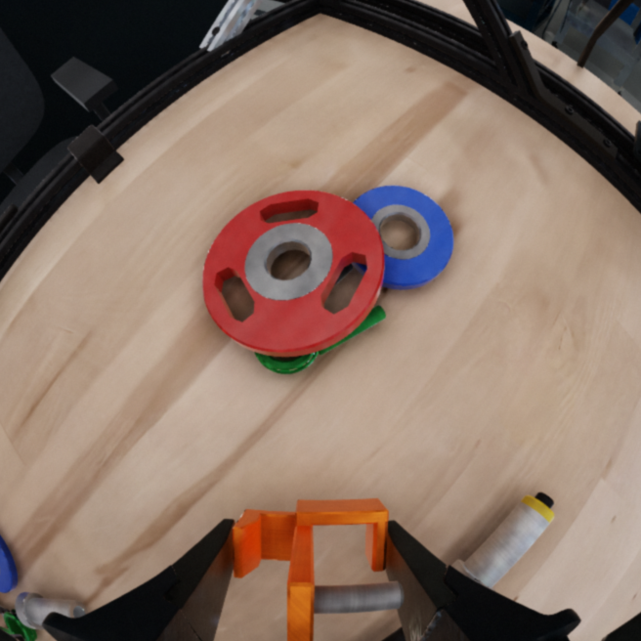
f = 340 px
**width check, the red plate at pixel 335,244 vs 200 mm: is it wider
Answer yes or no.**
no

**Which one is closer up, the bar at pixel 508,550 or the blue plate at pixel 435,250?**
the bar

